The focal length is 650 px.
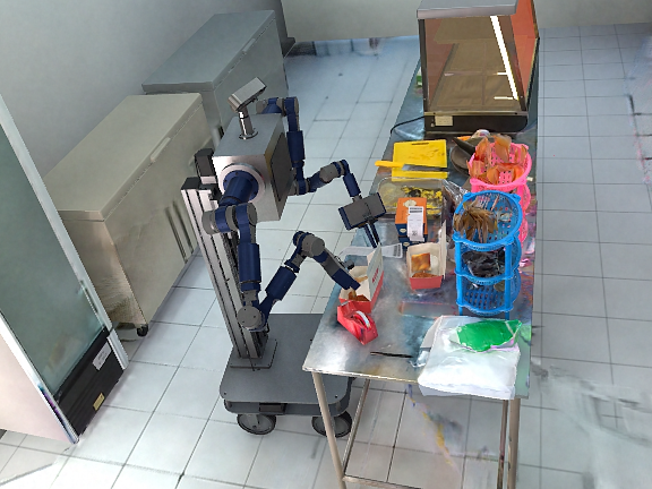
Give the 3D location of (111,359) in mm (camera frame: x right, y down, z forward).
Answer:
(-1078, 578, 3240)

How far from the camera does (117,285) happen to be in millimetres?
3279

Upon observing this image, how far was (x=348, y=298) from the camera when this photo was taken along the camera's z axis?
236.4 cm

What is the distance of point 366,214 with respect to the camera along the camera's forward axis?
2348mm

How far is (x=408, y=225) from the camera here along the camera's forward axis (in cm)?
244.1

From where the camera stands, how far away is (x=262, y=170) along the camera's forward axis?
211.2cm

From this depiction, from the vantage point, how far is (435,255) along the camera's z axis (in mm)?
2456

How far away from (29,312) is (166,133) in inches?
50.35

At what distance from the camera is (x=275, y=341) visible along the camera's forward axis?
292.7cm

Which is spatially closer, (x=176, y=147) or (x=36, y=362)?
(x=36, y=362)

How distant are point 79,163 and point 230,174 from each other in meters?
1.64

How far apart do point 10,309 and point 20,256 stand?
0.22m

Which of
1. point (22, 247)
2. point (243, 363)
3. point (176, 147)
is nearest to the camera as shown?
point (22, 247)

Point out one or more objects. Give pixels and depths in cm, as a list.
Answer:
- food box (442,251): 236.0 cm
- yellow cutting board (409,152): 309.2 cm
- orange sauce packets (483,148): 237.0 cm
- red tape dispenser (357,326): 215.6 cm

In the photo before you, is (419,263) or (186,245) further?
(186,245)

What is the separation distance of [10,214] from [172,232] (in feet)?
3.75

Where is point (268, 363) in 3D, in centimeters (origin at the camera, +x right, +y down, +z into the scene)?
(-24.9, 51.9, 282.4)

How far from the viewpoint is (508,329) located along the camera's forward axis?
2.03 m
